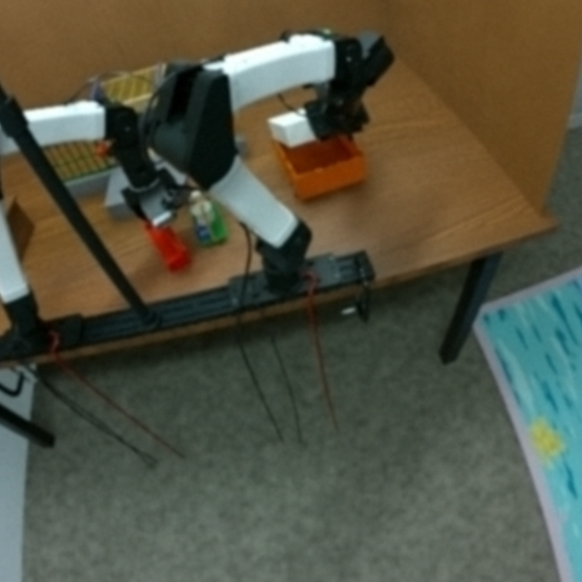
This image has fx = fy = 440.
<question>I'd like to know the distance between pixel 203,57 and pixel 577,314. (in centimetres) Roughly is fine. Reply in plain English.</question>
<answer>Around 159 centimeters, point to point.</answer>
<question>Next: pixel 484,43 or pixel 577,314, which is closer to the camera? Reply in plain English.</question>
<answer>Closer: pixel 484,43</answer>
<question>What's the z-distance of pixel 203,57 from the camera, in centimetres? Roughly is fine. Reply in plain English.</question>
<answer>It's roughly 112 centimeters from the lens.</answer>
